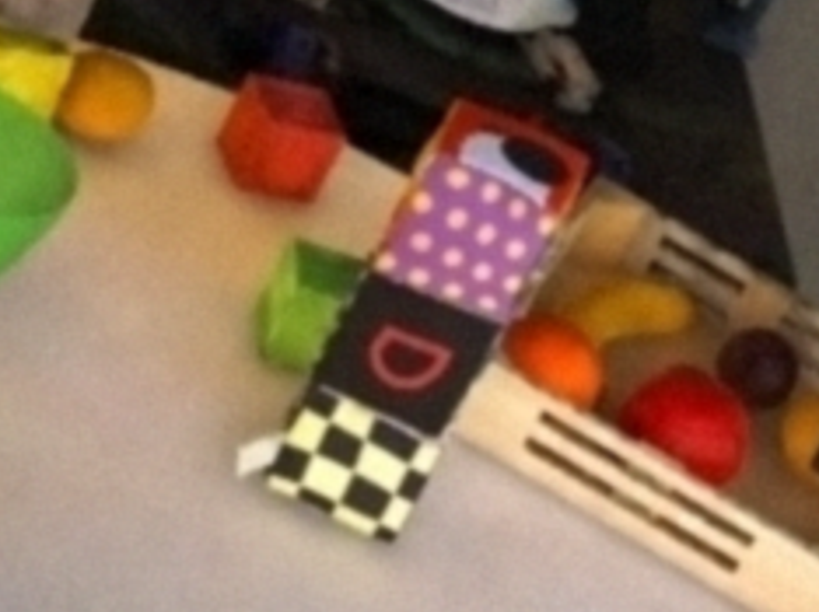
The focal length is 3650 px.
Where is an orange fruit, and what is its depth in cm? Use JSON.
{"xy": [544, 354], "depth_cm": 215.9}
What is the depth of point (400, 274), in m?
1.942
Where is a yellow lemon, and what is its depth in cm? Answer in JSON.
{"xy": [99, 96], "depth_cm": 220.5}
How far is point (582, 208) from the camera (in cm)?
236.1
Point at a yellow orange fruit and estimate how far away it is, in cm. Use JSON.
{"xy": [813, 414], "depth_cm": 229.9}
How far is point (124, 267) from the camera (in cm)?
213.7
